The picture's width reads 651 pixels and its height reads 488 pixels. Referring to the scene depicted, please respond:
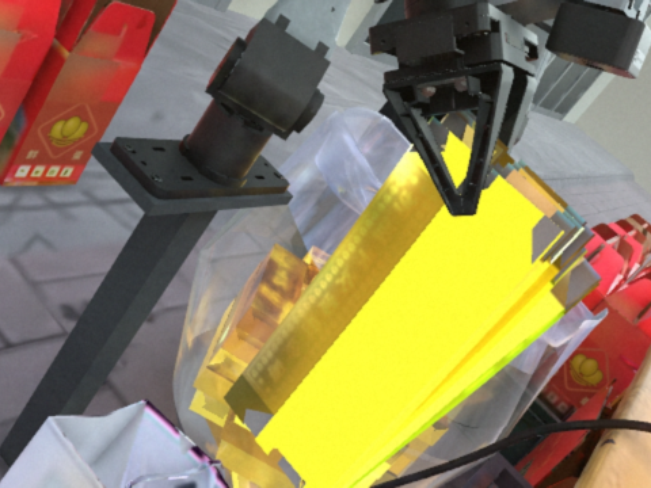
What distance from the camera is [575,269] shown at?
37.4 centimetres

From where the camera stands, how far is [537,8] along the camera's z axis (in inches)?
14.26

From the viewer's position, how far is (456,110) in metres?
0.374

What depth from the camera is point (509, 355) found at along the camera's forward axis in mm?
401

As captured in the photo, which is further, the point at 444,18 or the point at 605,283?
the point at 605,283

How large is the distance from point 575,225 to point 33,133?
90.4cm

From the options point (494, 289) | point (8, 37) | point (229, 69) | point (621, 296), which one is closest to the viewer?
point (494, 289)

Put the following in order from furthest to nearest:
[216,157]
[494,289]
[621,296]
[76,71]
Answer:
[621,296]
[76,71]
[216,157]
[494,289]

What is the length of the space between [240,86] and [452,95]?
25.5cm

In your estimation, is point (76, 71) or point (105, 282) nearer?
point (105, 282)

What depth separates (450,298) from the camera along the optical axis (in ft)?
1.291

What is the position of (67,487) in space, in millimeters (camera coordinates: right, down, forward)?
(-160, 151, 445)

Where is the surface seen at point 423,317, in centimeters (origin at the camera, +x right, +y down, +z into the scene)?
(5.7, 4.3, 40.3)

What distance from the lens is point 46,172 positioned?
44.80 inches

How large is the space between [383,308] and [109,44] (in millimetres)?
777

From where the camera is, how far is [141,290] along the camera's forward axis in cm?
70.7

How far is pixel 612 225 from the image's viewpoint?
1.622 metres

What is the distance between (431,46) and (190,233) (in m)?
0.404

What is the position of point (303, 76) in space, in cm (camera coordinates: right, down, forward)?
(-1.8, -14.0, 59.0)

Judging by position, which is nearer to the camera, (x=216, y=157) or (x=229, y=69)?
(x=229, y=69)

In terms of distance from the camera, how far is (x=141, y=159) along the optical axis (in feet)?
1.958

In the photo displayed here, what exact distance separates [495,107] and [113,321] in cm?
50.0

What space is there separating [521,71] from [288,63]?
251 millimetres
